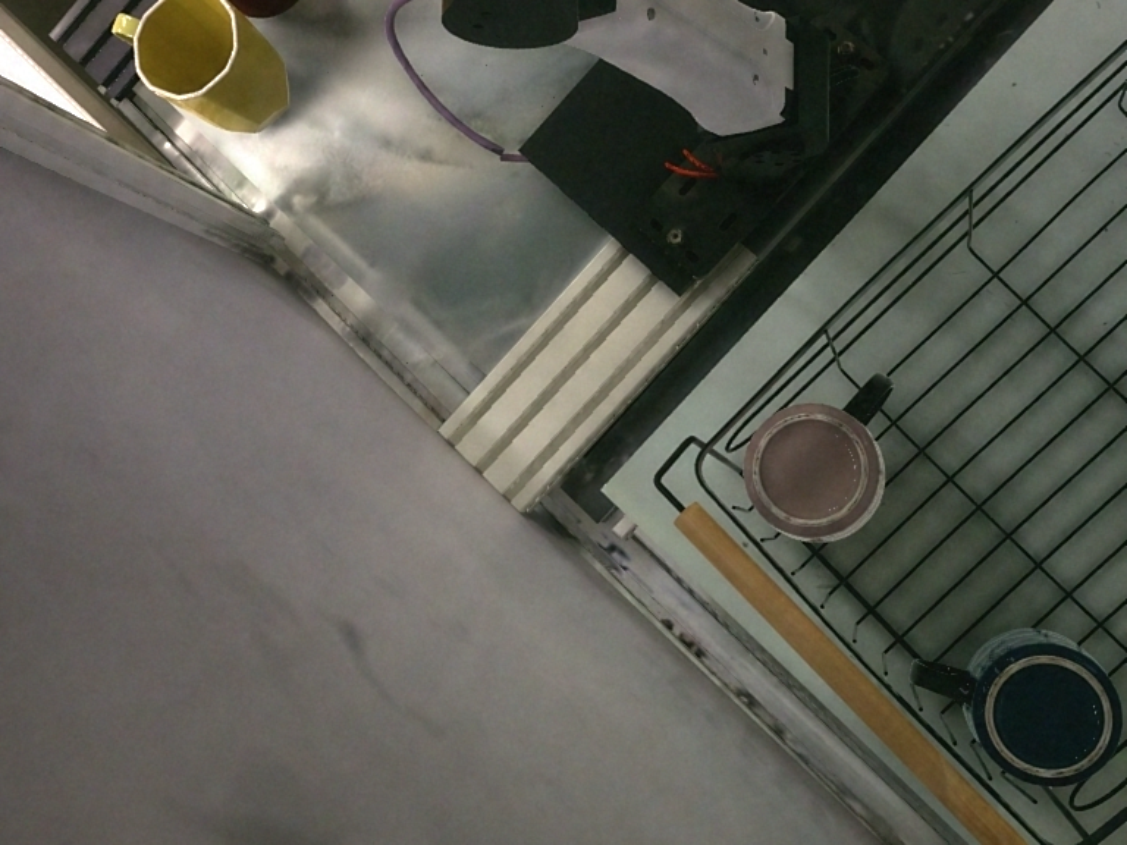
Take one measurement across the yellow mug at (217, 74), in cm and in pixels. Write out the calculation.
True span ≈ 12.1 cm
Opposite edges: (151, 7), (269, 126)
Apparent span = √((269 - 151)² + (126 - 7)²) = 168 px
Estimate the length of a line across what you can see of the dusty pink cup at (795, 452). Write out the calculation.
True span ≈ 8.3 cm
Opposite edges: (746, 447), (883, 461)
Apparent span = √((883 - 746)² + (461 - 447)²) = 138 px
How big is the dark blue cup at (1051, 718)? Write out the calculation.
True span ≈ 10.3 cm
Opposite edges: (979, 648), (1102, 767)
Apparent span = √((1102 - 979)² + (767 - 648)²) = 171 px
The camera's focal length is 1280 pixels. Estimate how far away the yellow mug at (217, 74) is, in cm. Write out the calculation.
Distance = focal length · true span / apparent span = 1280 · 12.1 / 168 = 92.2 cm
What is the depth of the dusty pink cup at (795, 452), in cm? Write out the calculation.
Distance = focal length · true span / apparent span = 1280 · 8.3 / 138 = 77.0 cm
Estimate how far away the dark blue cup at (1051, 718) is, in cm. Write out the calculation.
Distance = focal length · true span / apparent span = 1280 · 10.3 / 171 = 77.1 cm
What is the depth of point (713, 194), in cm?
90.3
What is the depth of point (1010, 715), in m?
0.75
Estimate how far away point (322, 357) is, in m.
0.88
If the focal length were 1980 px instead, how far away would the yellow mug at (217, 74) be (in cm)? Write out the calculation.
Distance = focal length · true span / apparent span = 1980 · 12.1 / 168 = 142.6 cm
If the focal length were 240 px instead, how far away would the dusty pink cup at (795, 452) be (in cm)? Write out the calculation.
Distance = focal length · true span / apparent span = 240 · 8.3 / 138 = 14.4 cm
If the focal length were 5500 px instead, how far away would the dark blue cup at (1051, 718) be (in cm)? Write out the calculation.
Distance = focal length · true span / apparent span = 5500 · 10.3 / 171 = 331.3 cm
